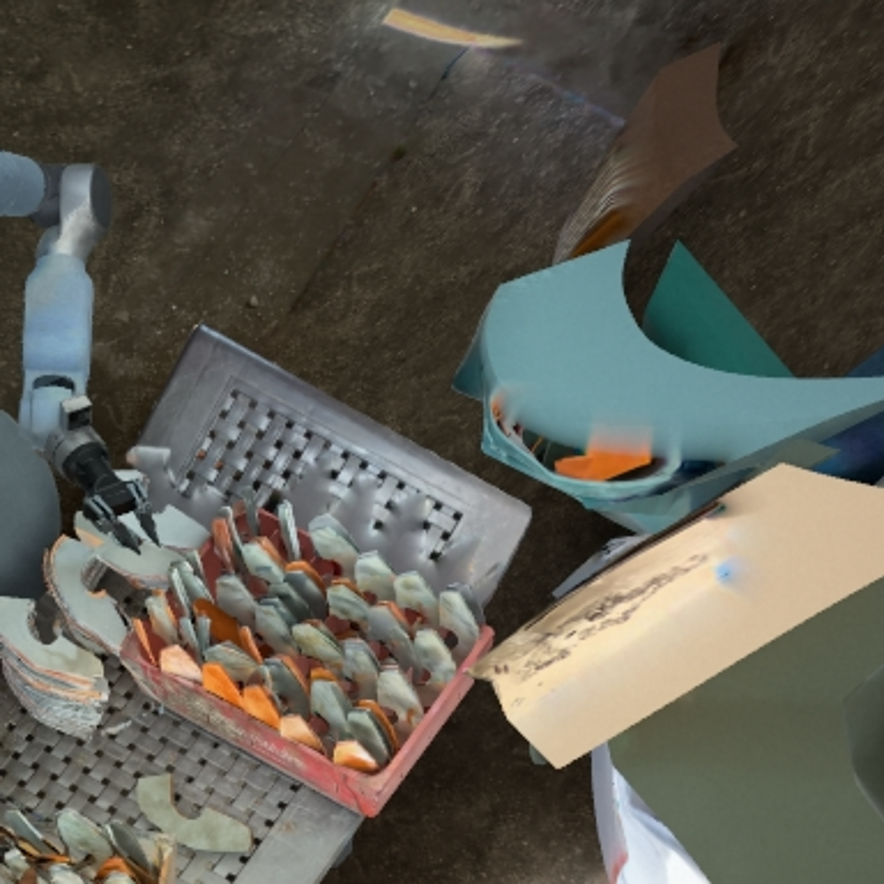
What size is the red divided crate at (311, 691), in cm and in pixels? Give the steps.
Real span ~ 45.3 cm
Edges: (170, 563), (441, 727)
Apparent span = sqrt((441 - 170)**2 + (727 - 563)**2) = 317 px
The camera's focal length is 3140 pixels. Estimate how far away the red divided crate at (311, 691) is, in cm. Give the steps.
Distance from the camera = focal length * real span / apparent span = 3140 * 45.3 / 317 = 448.7 cm
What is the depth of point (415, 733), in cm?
444.5
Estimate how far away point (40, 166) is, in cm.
451.2
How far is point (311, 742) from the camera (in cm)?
440.4
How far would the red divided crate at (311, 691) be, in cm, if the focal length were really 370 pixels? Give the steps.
Distance from the camera = focal length * real span / apparent span = 370 * 45.3 / 317 = 52.9 cm
